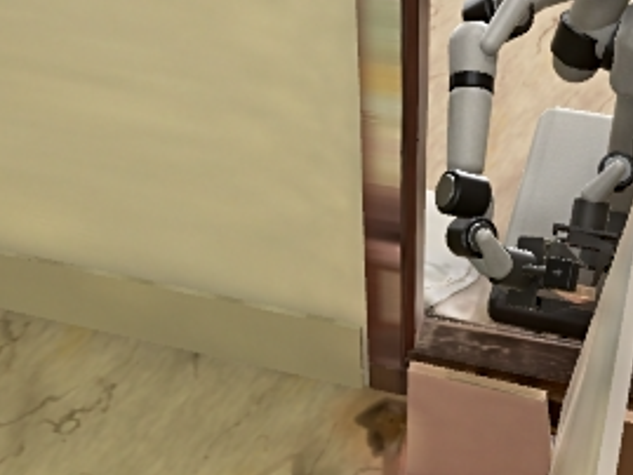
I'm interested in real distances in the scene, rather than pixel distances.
Q1. I'd like to know the distance between point (412,304) and point (549,328).
A1. It's about 0.29 m.

Q2. Compare point (490,163) with point (358,346): which one is closer to the camera?
A2. The closer one is point (358,346).

Q3. Tell me the distance from the viewpoint to point (549,328).
A3. I'd estimate 2.18 m.

Q4. Which object has the greater depth, point (316,121) or point (412,304)?
A4. Point (412,304).

Q5. Is point (50,226) at less than 1.7 m from the camera?
A5. No

Q6. what depth is point (290,224) at
A6. It's about 1.95 m away.

